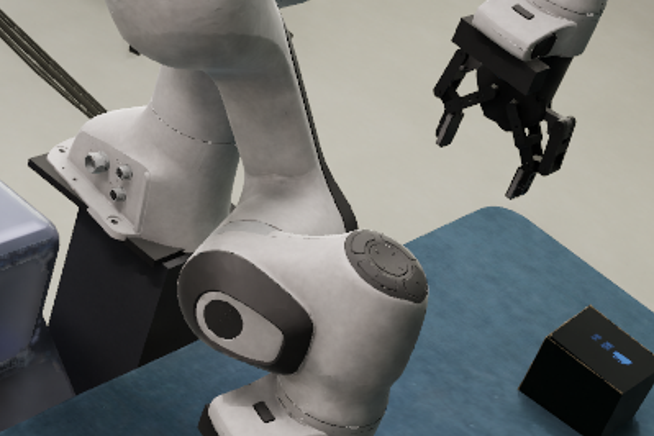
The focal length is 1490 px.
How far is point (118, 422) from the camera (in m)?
1.463
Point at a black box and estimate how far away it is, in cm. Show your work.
Pixel: (564, 382)
Edges: (559, 419), (622, 330)
Span in the image = √((622 − 559)² + (419 − 330)²) = 109 px
Physical span ≈ 13.3 cm
Distance = focal length × physical span / span in the image = 1490 × 13.3 / 109 = 181.8 cm
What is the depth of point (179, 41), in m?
0.986
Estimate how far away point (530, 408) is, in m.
1.749
